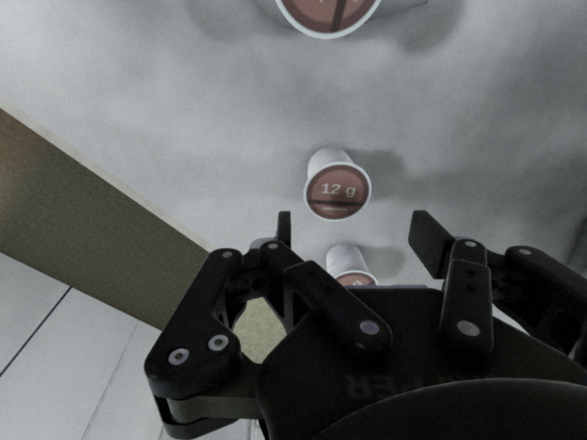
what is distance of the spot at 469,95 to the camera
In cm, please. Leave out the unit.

21.1

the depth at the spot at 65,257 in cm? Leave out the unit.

127.1

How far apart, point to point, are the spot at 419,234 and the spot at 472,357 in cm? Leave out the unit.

9.1

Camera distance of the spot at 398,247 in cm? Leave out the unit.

29.3

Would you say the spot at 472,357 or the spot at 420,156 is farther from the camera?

spot at 420,156

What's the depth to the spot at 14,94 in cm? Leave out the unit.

20.2

